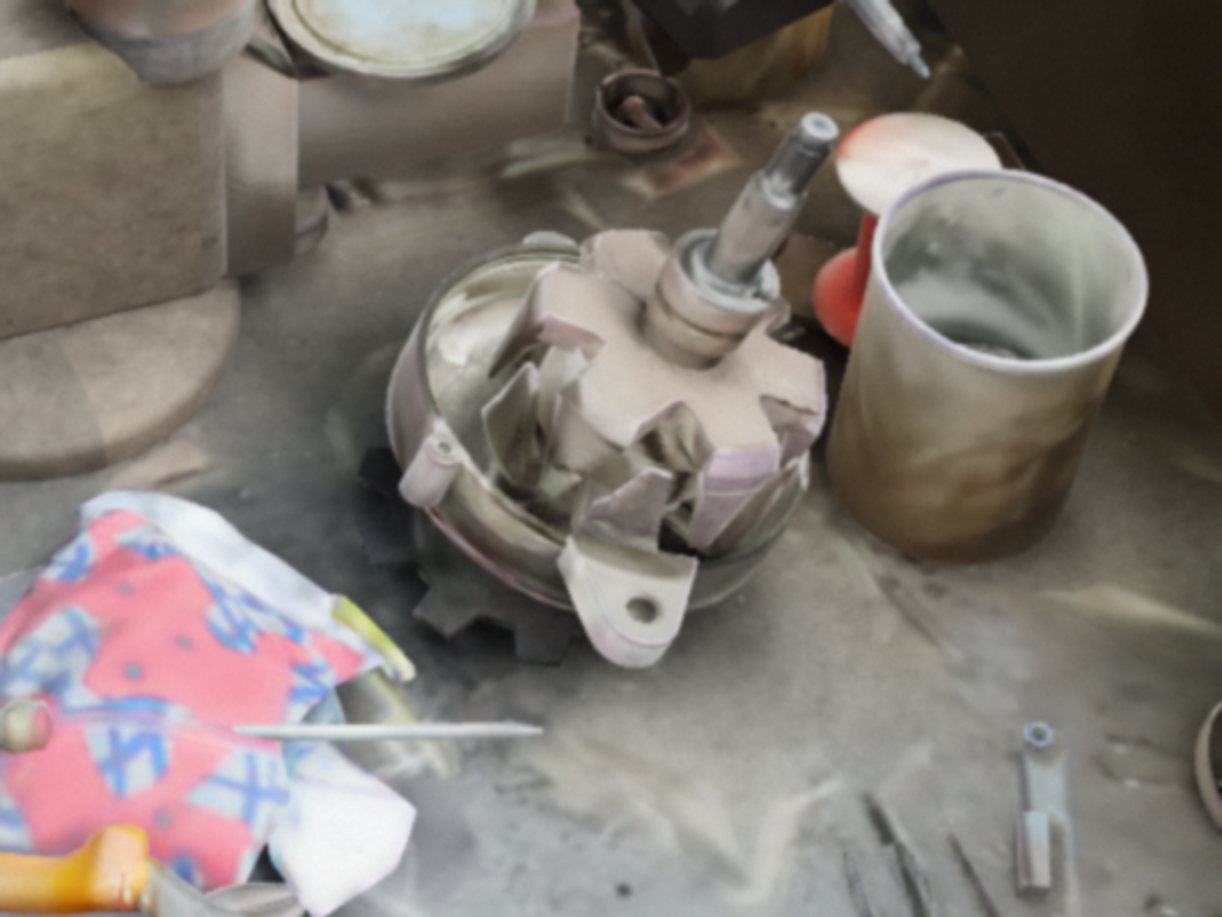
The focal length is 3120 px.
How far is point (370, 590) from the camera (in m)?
1.01
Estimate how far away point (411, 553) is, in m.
1.00
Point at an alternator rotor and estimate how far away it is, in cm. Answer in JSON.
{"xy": [677, 429], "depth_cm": 93.2}
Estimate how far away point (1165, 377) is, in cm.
109.1
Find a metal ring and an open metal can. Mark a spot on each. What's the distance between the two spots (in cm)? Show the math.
Metal ring: at (675, 97), depth ~ 115.6 cm
Open metal can: at (920, 448), depth ~ 99.2 cm
Difference across the image ~ 15.1 cm
Depth difference = 115.6 - 99.2 = 16.4 cm
Distance = sqrt(difference across the image**2 + depth difference**2) = sqrt(15.1**2 + 16.4**2) = 22.3 cm
